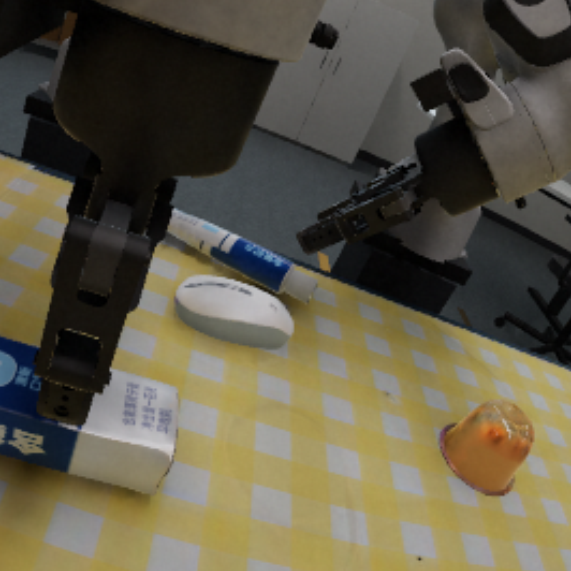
1. the white computer mouse at (x=235, y=301) vs the toothpaste tube at (x=213, y=237), which is further away
Reply in plain English.
The toothpaste tube is more distant.
2. Could you check which is nearer to the camera, the spot at pixel (x=149, y=391) or the orange jelly cup at (x=505, y=438)? Reply in plain English.
Looks like the spot at pixel (x=149, y=391).
3. Which of these is closer to the viewer: the spot at pixel (x=529, y=106) or the spot at pixel (x=86, y=95)? Reply in plain English.
The closer one is the spot at pixel (x=86, y=95).
4. how much further is the spot at pixel (x=406, y=235) than the spot at pixel (x=514, y=24) from the cam
Reply in plain English.
Approximately 379 mm.
5. the depth at the spot at pixel (x=271, y=438)? Reply in plain English.
Approximately 373 mm.
